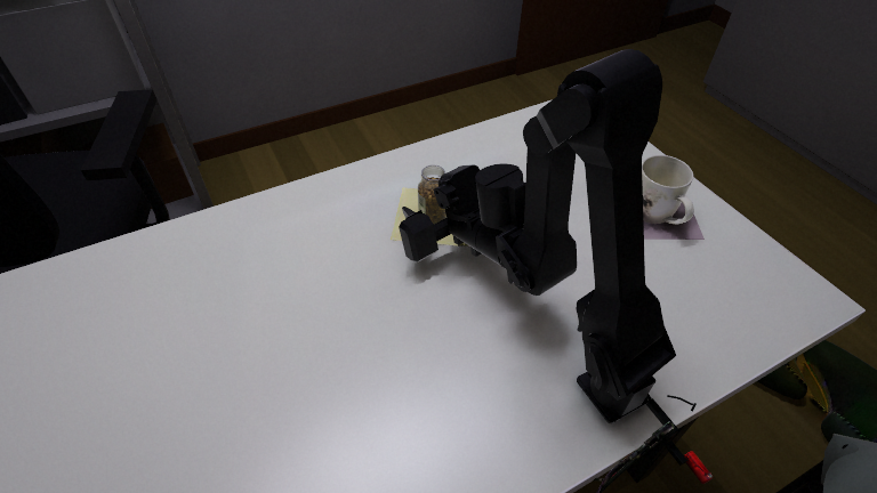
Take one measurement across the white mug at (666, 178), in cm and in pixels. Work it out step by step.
Actual span ~ 10.4 cm
Edge pixels: (666, 155), (668, 222)
Apparent span = sqrt((668 - 666)**2 + (222 - 155)**2) = 67 px
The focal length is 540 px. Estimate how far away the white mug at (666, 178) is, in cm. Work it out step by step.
Distance = focal length * actual span / apparent span = 540 * 10.4 / 67 = 83.8 cm
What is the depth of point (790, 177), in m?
2.051
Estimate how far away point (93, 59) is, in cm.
134.2
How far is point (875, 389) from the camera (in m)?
1.365
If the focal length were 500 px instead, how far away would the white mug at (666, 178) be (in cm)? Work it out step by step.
Distance = focal length * actual span / apparent span = 500 * 10.4 / 67 = 77.6 cm
